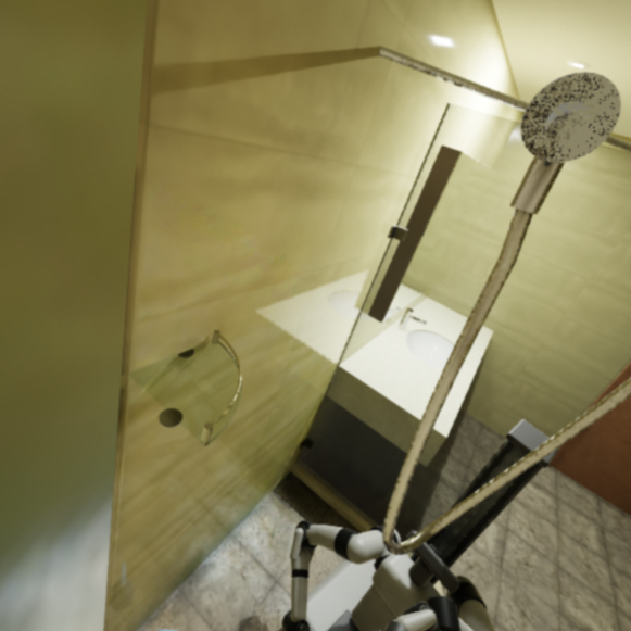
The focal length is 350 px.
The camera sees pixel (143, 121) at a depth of 42.9 cm.
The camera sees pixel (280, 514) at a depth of 187.0 cm.
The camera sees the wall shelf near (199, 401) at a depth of 62.1 cm.
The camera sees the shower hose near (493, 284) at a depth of 29.9 cm.
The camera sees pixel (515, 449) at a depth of 99.9 cm.
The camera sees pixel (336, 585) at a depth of 149.0 cm.
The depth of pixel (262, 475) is 165.1 cm.
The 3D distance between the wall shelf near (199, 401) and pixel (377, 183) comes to 82.1 cm.
